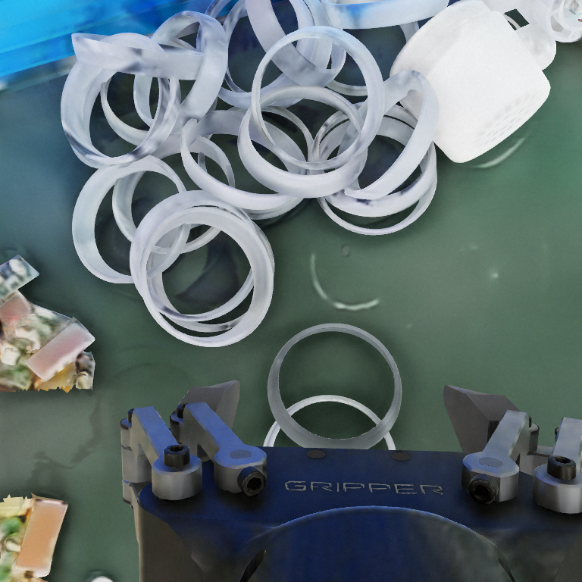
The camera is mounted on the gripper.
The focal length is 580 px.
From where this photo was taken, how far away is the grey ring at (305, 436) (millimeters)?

Maybe 253 mm.

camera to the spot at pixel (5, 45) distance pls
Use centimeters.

Somewhere near 29.3 cm.

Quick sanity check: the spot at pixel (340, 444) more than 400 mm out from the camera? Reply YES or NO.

NO

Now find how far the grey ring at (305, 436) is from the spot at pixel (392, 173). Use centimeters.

That's roughly 11.9 cm.

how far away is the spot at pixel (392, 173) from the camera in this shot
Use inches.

It's 9.8 in away.

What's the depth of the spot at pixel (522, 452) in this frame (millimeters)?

Around 145 mm.

